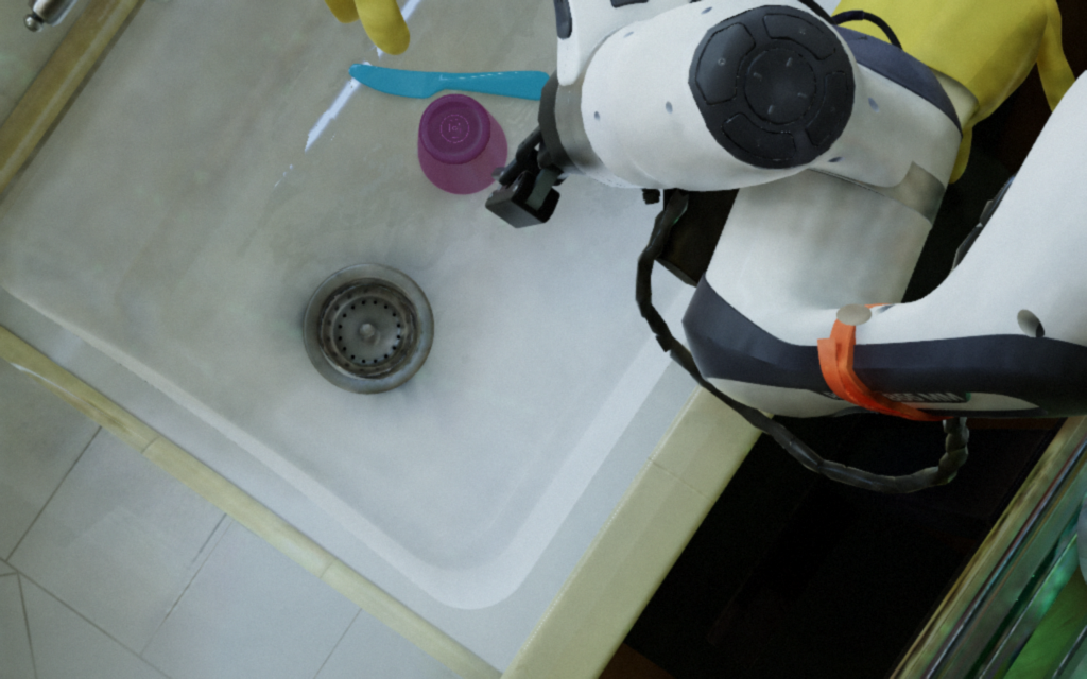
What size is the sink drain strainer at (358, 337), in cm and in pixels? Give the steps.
True size ~ 8.1 cm
Endpoints: (333, 363), (400, 297)
Apparent size = sqrt((400 - 333)**2 + (363 - 297)**2) = 94 px
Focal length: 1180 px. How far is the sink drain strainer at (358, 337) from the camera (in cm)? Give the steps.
Depth = focal length * true size / apparent size = 1180 * 8.1 / 94 = 101.7 cm
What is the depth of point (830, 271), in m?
0.55
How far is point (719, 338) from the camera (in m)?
0.56
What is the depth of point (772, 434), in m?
0.72
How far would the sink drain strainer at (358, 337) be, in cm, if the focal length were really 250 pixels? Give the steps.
Depth = focal length * true size / apparent size = 250 * 8.1 / 94 = 21.5 cm
